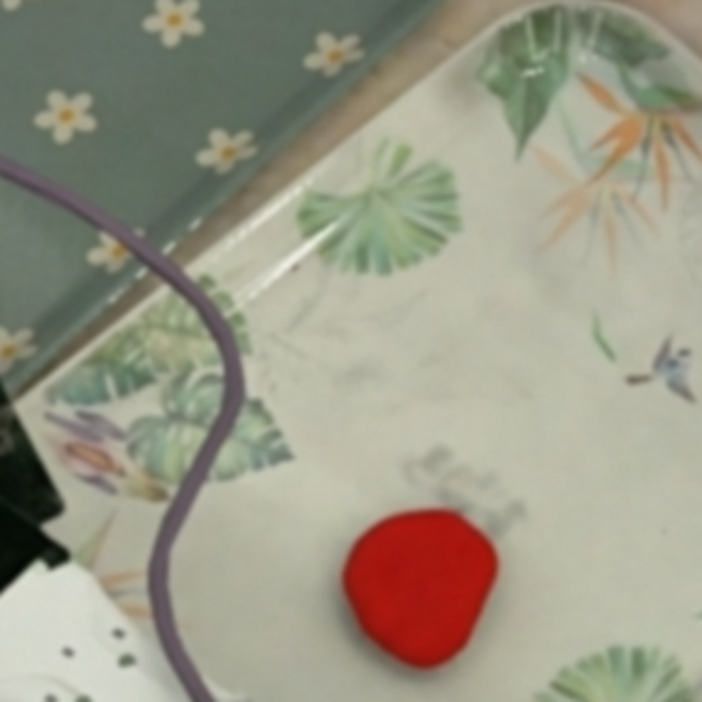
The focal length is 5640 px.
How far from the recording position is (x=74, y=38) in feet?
8.281

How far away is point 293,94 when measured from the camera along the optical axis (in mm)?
2505

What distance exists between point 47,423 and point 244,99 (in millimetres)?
187

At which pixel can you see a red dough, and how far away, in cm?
(413, 614), 235.0 cm

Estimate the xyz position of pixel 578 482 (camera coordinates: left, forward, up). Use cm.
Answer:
(-9.7, 240.3, -5.6)

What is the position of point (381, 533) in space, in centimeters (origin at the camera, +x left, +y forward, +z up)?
(-1.3, 237.0, -7.7)

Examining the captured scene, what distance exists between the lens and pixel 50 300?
2.456m

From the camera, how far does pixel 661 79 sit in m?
2.495

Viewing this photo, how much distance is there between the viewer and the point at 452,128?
2492 millimetres

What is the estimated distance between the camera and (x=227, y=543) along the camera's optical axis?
2394 mm

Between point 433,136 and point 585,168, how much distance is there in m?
0.069

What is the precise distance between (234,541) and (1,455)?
0.277 meters

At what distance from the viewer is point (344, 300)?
2.451 meters

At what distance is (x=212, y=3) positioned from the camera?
2531mm
